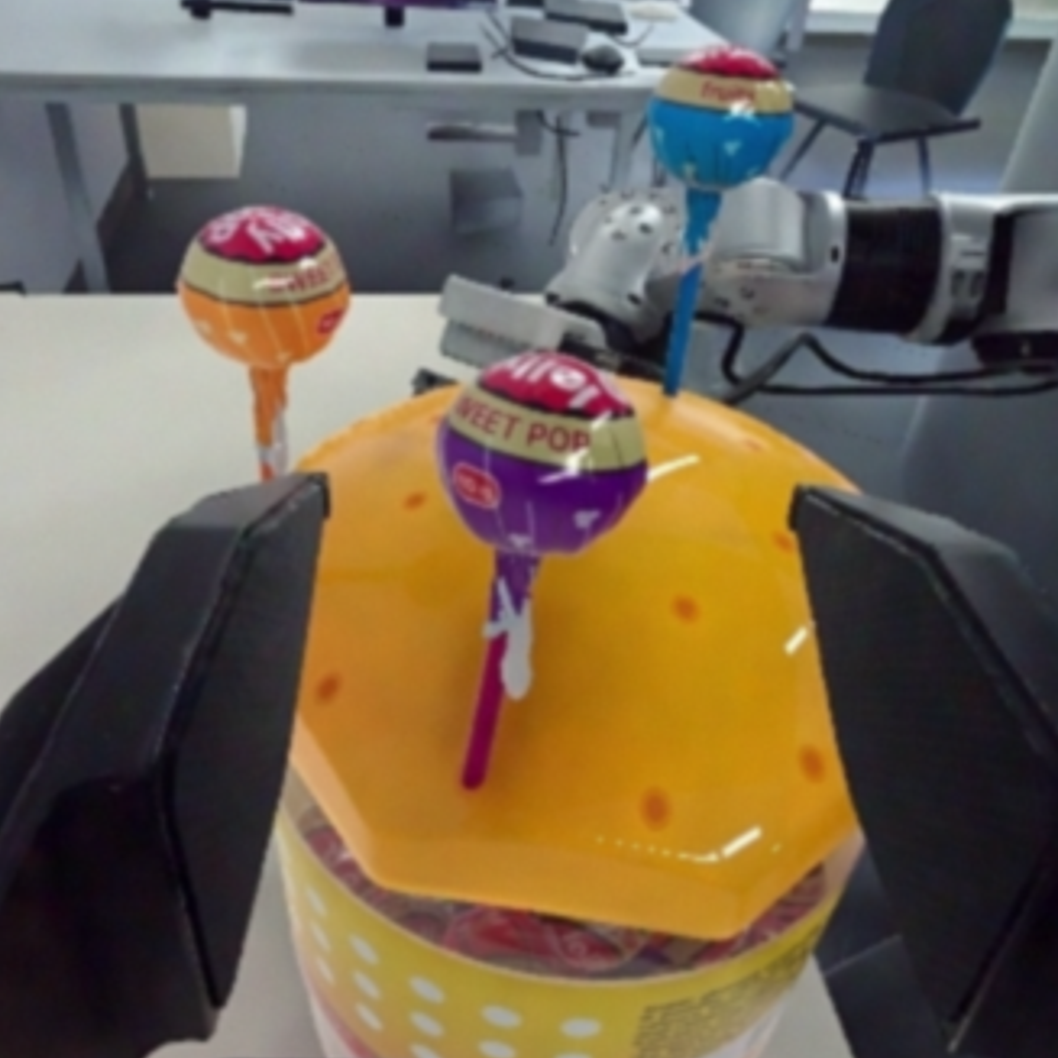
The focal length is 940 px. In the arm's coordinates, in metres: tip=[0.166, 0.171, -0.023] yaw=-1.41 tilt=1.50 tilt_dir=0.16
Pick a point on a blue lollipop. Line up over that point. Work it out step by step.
Blue lollipop: at (729, 114)
Where the gripper would land: (556, 541)
Error right in the picture ~ 0.031 m
Error up in the picture ~ 0.083 m
Picture right, in the arm's axes = (cos(yaw), sin(yaw)) = (cos(-1.41), sin(-1.41)) = (0.160, -0.987)
Picture up, in the arm's axes = (-sin(yaw), cos(yaw)) = (0.987, 0.160)
Move = error right * picture right + error up * picture up = 0.031 * (0.160, -0.987) + 0.083 * (0.987, 0.160) = (0.087, -0.017) m
New position = tip + move = (0.166, 0.171) + (0.087, -0.017) = (0.253, 0.154) m
Distance to move = sqrt(0.087**2 + (-0.017)**2) = 0.089 m
Already lined up (within 0.02 m)? 0.089 >= 0.02, so no
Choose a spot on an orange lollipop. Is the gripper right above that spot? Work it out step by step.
Orange lollipop: at (296, 289)
Where the gripper would land: (556, 541)
Error right in the picture ~ -0.038 m
Error up in the picture ~ 0.046 m
Picture right, in the arm's axes = (cos(yaw), sin(yaw)) = (cos(-1.41), sin(-1.41)) = (0.160, -0.987)
Picture up, in the arm's axes = (-sin(yaw), cos(yaw)) = (0.987, 0.160)
Move = error right * picture right + error up * picture up = -0.038 * (0.160, -0.987) + 0.046 * (0.987, 0.160) = (0.039, 0.045) m
New position = tip + move = (0.166, 0.171) + (0.039, 0.045) = (0.205, 0.216) m
Distance to move = sqrt(0.039**2 + 0.045**2) = 0.060 m
Lined up (within 0.02 m)? 0.060 >= 0.02, so no
